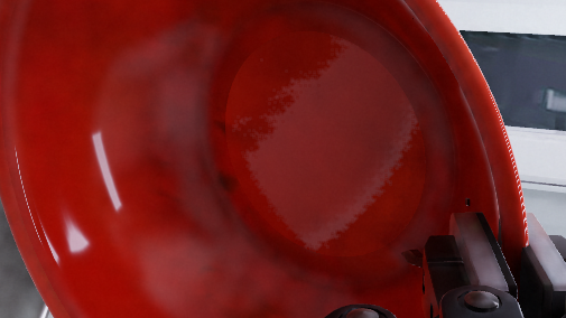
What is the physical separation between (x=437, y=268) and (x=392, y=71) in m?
0.080

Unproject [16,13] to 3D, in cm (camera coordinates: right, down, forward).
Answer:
(-7.1, -3.9, 21.0)

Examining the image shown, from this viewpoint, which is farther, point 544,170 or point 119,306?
point 544,170

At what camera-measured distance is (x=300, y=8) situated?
0.717 feet

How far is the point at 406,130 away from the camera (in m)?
0.211

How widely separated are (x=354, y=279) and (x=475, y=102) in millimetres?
110

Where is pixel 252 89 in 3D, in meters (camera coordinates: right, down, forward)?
(-0.009, -0.021, 0.238)

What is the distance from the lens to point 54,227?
9.50 inches

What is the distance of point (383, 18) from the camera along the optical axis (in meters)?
0.202

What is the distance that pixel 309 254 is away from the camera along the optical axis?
24.5cm

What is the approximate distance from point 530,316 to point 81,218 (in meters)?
0.154

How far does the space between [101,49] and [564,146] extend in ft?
6.434

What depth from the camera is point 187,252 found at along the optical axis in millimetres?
255

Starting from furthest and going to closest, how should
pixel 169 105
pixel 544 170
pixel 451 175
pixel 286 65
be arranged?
pixel 544 170 → pixel 169 105 → pixel 286 65 → pixel 451 175

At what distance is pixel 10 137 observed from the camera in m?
0.230

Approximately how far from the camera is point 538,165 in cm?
196.8

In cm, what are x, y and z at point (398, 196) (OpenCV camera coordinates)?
(3.3, 1.1, 21.9)

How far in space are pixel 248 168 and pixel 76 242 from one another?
2.30 inches

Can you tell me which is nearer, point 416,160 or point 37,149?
point 416,160

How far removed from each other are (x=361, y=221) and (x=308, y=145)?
2.8 centimetres

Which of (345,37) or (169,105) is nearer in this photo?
(345,37)

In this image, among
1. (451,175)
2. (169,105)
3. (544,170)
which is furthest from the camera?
(544,170)

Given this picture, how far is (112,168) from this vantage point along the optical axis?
9.82 inches
